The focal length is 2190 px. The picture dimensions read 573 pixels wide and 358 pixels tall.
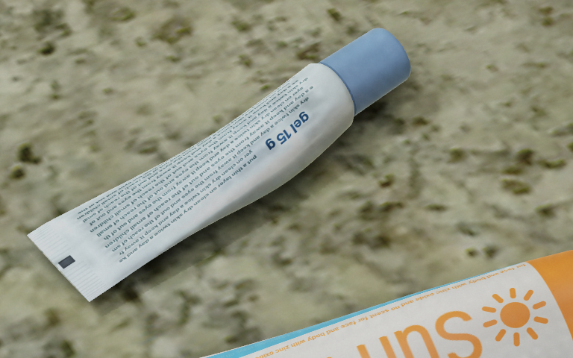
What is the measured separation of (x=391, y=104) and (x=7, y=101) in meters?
0.104

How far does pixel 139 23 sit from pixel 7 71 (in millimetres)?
40

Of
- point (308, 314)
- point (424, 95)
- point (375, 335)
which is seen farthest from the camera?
point (424, 95)

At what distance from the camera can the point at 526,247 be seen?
0.553 metres

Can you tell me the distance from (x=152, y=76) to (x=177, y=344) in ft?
0.313

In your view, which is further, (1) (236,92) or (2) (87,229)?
(1) (236,92)

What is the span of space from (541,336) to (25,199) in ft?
0.486

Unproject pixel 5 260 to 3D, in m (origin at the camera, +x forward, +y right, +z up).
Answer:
(0.554, -0.071, -0.021)

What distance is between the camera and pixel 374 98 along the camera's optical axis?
0.575 metres

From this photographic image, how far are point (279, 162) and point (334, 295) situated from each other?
3.9 centimetres

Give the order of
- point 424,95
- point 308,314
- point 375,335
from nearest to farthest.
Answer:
point 375,335, point 308,314, point 424,95

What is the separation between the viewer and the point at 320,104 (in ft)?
1.849

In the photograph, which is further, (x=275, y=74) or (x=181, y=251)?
(x=275, y=74)

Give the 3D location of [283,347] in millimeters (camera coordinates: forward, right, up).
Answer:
(505, -1, -39)

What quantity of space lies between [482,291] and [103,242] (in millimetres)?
101

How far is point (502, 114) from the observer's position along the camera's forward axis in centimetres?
58.6

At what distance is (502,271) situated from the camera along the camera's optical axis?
0.510 m

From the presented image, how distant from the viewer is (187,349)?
0.533 meters

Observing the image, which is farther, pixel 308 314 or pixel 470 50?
pixel 470 50

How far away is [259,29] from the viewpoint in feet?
2.007

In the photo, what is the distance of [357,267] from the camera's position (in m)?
0.550

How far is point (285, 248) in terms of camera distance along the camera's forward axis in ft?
1.821

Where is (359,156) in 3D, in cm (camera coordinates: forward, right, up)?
(57.7, 1.9, 0.6)
